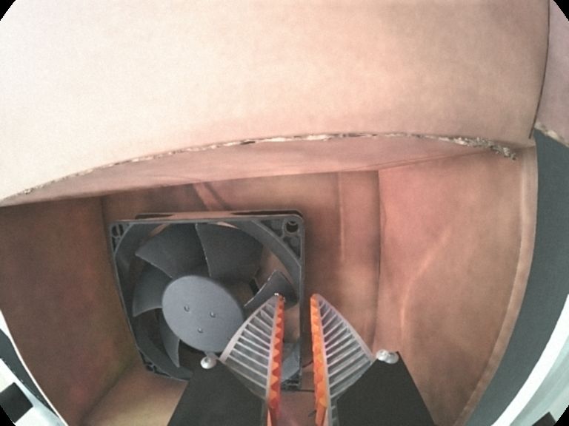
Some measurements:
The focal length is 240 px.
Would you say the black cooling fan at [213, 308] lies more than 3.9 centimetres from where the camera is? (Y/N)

Y.

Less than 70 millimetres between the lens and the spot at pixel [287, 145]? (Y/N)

Y.

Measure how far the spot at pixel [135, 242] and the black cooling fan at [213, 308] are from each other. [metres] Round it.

Estimated: 0.05 metres.

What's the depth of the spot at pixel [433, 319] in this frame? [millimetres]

59 millimetres.

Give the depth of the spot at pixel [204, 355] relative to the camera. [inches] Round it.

Estimated at 5 inches.

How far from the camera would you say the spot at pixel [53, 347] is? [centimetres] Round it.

Roughly 6 centimetres from the viewpoint.

